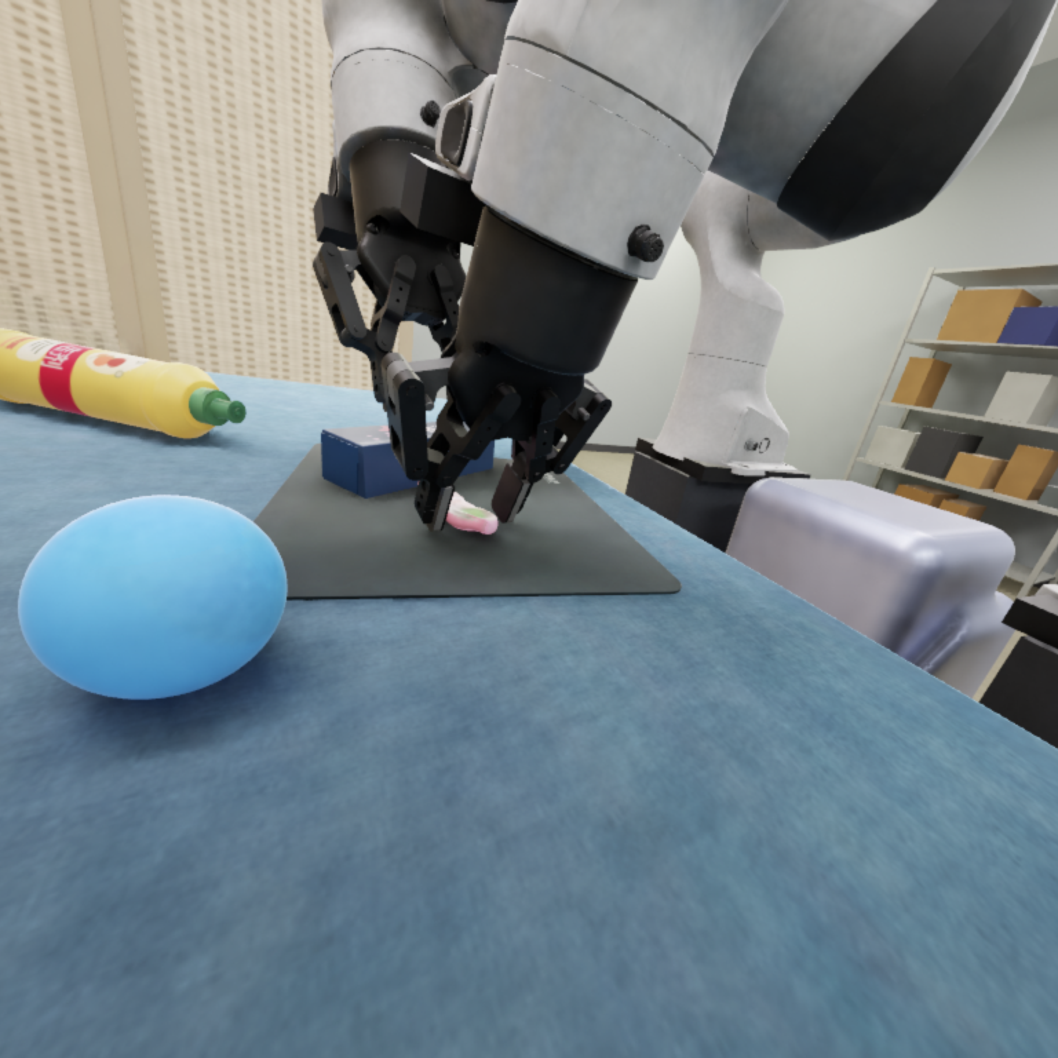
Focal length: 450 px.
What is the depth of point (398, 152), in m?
0.295
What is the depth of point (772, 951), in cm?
10.5
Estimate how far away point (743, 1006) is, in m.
0.095
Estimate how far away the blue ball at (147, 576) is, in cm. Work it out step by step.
Real size: about 5.8 cm
Edge pixels: (128, 499), (177, 695)
Size in the image = sqrt((177 - 128)^2 + (695 - 499)^2) = 202 px
Distance = focal length * real size / size in the image = 450 * 5.8 / 202 = 12.9 cm
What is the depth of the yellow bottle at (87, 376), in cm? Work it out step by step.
Real size: about 5.6 cm
Edge pixels: (80, 414), (93, 348)
Size in the image = sqrt((93 - 80)^2 + (414 - 348)^2) = 67 px
Distance = focal length * real size / size in the image = 450 * 5.6 / 67 = 37.6 cm
